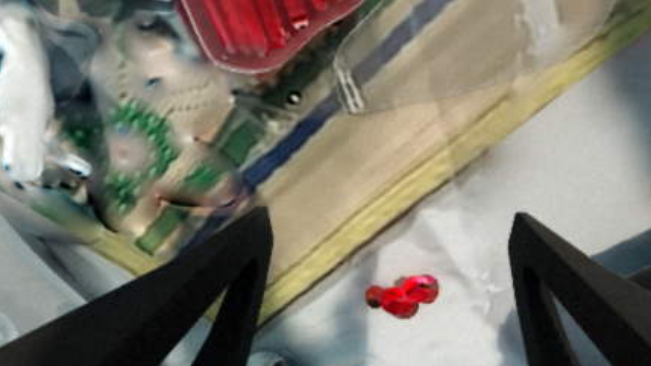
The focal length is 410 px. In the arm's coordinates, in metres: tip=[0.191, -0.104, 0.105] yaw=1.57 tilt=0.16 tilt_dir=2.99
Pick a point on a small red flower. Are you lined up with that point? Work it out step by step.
Small red flower: at (398, 304)
Going straight down, the gripper lands at: (387, 108)
Error right in the image ≈ 0.008 m
Error up in the image ≈ -0.120 m
Image right, in the arm's axes = (cos(yaw), sin(yaw)) = (cos(1.57), sin(1.57)) = (0.001, 1.000)
Image up, in the arm's axes = (-sin(yaw), cos(yaw)) = (-1.000, 0.001)
Move = error right × image right + error up × image up = 0.008 × (0.001, 1.000) + (-0.120) × (-1.000, 0.001) = (0.120, 0.008) m
Goal = tip + move = (0.191, -0.104) + (0.120, 0.008) = (0.311, -0.096) m
Distance to move = √(0.120² + 0.008²) = 0.120 m
Lined up (within 0.02 m)? 0.120 ≥ 0.02, so no
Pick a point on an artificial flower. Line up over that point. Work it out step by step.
Artificial flower: at (34, 88)
Going straight down, the gripper lands at: (387, 108)
Error right in the image ≈ -0.132 m
Error up in the image ≈ 0.026 m
Image right, in the arm's axes = (cos(yaw), sin(yaw)) = (cos(1.57), sin(1.57)) = (0.001, 1.000)
Image up, in the arm's axes = (-sin(yaw), cos(yaw)) = (-1.000, 0.001)
Move = error right × image right + error up × image up = -0.132 × (0.001, 1.000) + 0.026 × (-1.000, 0.001) = (-0.026, -0.132) m
Goal = tip + move = (0.191, -0.104) + (-0.026, -0.132) = (0.165, -0.236) m
Distance to move = √((-0.026)² + (-0.132)²) = 0.135 m
Lined up to begin with (within 0.02 m)? 0.135 ≥ 0.02, so no
